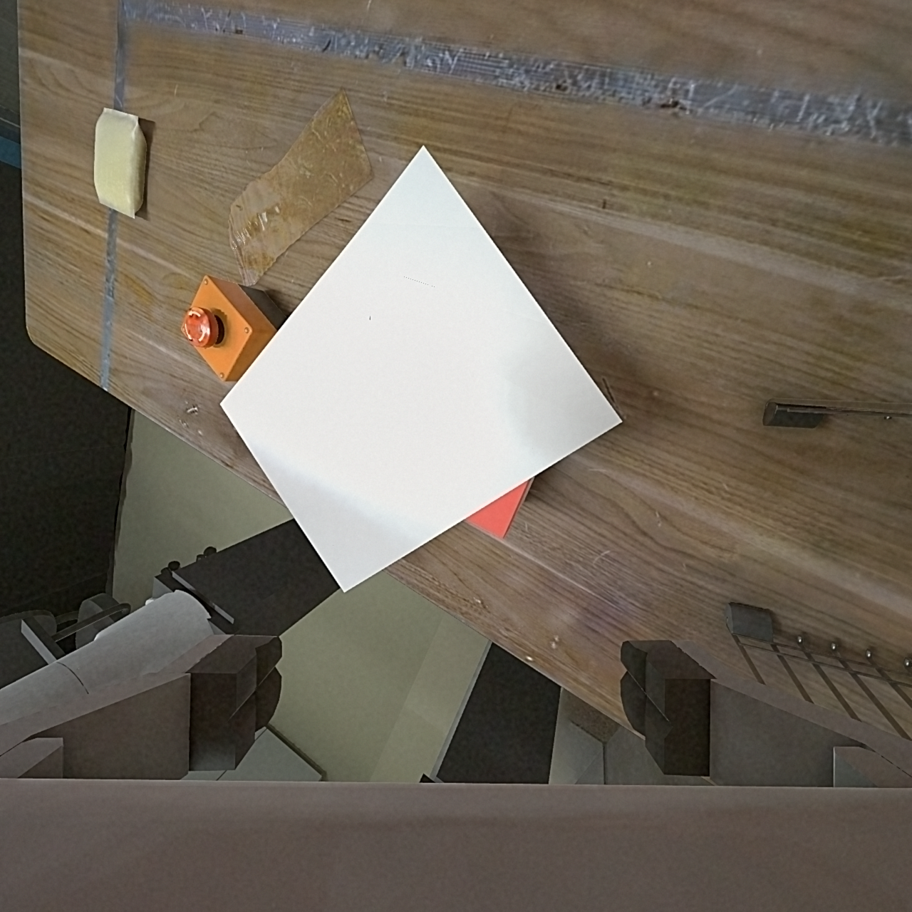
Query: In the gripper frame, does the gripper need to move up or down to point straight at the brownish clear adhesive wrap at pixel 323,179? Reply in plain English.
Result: In the tool frame, the vertical direction toward the brownish clear adhesive wrap at pixel 323,179 is up.
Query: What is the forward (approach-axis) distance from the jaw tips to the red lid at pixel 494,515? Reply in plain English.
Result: Roughly 18.0 cm ahead of the tips.
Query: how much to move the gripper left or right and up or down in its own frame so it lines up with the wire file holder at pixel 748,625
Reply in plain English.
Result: The alignment correction needed for the wire file holder at pixel 748,625 in the tool frame is 22.4 cm right and 7.8 cm down.
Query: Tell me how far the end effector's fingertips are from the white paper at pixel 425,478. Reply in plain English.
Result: Roughly 19.7 cm.
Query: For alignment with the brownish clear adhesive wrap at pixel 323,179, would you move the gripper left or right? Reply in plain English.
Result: Pretty sure it's left.
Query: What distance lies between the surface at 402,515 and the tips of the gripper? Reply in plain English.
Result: The fingertips are 21.2 cm from the surface at 402,515.
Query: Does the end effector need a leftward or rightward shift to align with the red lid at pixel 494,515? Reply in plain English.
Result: Should be right.
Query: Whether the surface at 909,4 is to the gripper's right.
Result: Yes
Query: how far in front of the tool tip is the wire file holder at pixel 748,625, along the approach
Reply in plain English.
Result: 18.9 cm.
